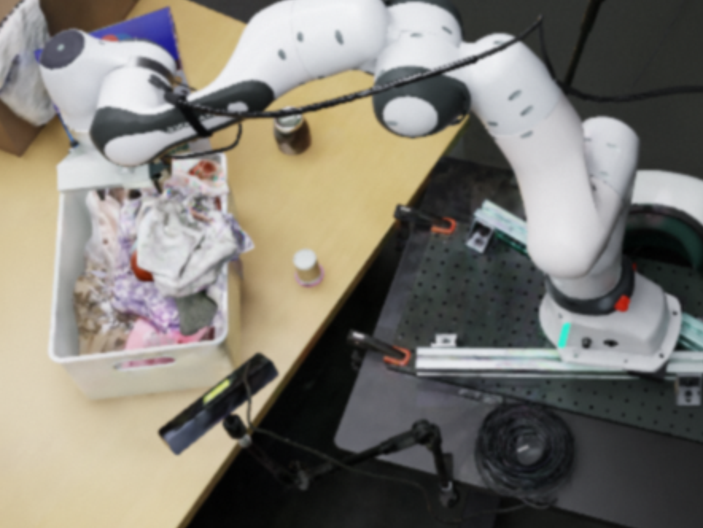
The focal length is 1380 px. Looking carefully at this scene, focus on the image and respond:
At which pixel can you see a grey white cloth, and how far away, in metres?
[193,263], 2.210 metres

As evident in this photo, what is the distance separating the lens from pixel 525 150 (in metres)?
1.82

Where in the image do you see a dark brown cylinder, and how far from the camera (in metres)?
[288,140], 2.510 metres

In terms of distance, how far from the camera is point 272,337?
2.35 meters

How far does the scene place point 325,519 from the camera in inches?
116.58

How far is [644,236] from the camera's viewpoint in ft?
7.63

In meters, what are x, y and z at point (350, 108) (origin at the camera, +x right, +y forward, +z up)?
(-0.002, 2.589, 0.292)

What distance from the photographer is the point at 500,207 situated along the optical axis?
2.36 m

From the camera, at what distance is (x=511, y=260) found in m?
2.35

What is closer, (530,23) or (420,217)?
(420,217)

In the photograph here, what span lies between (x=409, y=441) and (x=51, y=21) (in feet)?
3.73

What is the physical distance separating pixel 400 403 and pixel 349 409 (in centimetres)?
8.4

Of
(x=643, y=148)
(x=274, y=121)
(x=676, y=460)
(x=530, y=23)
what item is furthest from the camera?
(x=530, y=23)

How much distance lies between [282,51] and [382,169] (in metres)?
0.77

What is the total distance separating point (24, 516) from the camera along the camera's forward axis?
2.23 metres

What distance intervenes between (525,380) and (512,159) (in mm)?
505

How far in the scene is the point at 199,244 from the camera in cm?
221.3

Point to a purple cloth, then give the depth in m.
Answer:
(142, 295), 2.245 m

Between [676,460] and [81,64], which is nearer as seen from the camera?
[81,64]

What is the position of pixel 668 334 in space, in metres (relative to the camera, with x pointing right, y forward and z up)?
(0.500, 2.178, -0.112)
